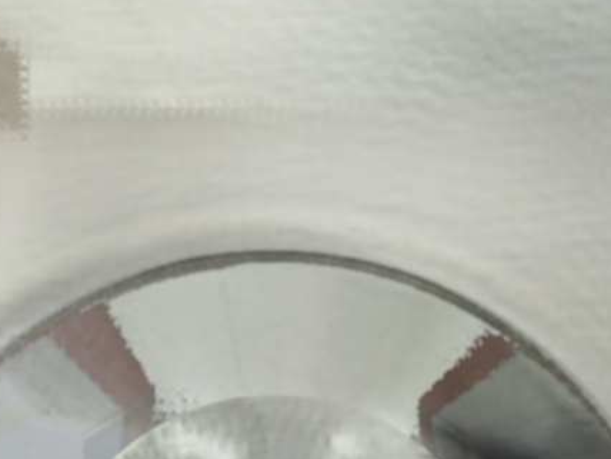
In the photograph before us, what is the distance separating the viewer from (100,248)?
123 millimetres

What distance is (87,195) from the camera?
0.124 metres

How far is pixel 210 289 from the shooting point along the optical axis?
125 millimetres

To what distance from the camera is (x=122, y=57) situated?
12.4cm

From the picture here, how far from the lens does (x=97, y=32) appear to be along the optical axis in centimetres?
12.4

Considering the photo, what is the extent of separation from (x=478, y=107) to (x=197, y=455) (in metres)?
0.047

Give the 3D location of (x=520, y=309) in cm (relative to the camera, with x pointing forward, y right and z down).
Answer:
(12.3, 2.0, 0.7)

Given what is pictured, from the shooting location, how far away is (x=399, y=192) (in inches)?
4.85

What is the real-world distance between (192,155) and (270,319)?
0.018 meters

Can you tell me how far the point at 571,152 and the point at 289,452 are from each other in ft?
0.141

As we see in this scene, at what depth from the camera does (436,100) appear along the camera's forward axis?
12.4 cm

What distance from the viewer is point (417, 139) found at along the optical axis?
12.3 centimetres

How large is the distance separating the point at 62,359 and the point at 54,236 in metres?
0.012

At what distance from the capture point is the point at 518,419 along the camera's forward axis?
128 mm

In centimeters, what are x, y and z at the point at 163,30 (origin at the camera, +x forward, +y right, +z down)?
(12.4, -1.3, -1.9)

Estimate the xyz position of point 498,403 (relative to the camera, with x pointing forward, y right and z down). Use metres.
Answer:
(0.128, 0.019, 0.017)
